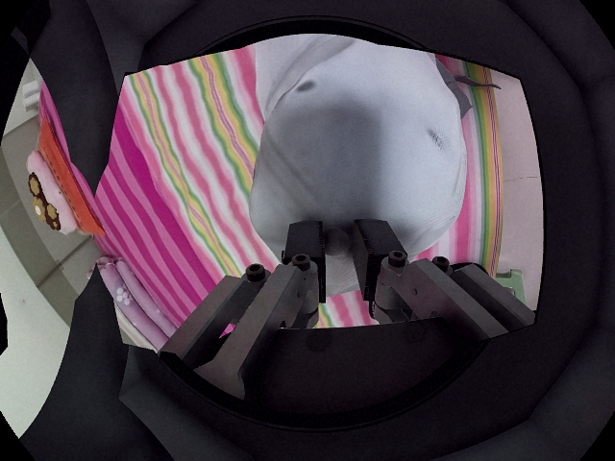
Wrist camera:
How much distance separates the camera from the pink pillow at x=47, y=202? 79.1 cm.
Between the spot at x=517, y=82 and the spot at x=297, y=63, which is further from where the shot was taken? The spot at x=517, y=82.
Please determine how far apart the pink pillow at x=47, y=202 and the spot at x=297, y=63 are. 155.9 cm.
Depth to the spot at x=61, y=255, please. 100.5 cm.
What's the camera's distance to the spot at x=323, y=308? 59.8 cm.
How far does the camera sit from the spot at x=314, y=97? 8.7 cm.
